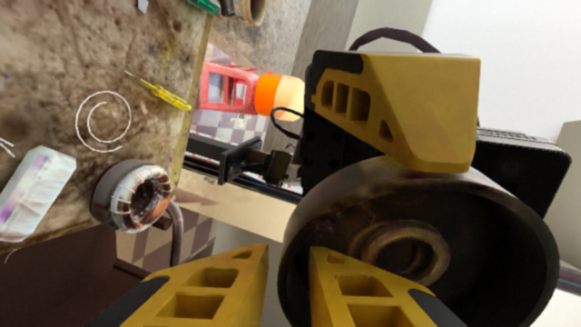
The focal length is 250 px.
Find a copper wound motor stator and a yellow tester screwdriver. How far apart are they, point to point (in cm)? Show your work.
Copper wound motor stator: at (149, 199), depth ≈ 33.4 cm
Yellow tester screwdriver: at (180, 102), depth ≈ 36.3 cm
Difference across the image ≈ 14.0 cm
Depth difference = 36.3 - 33.4 = 2.9 cm
Straight-line distance = sqrt(difference across the image^2 + depth difference^2) = sqrt(14.0^2 + 2.9^2) = 14.3 cm
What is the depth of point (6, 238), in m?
0.196
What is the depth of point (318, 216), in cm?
6.7
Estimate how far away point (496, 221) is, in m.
0.082
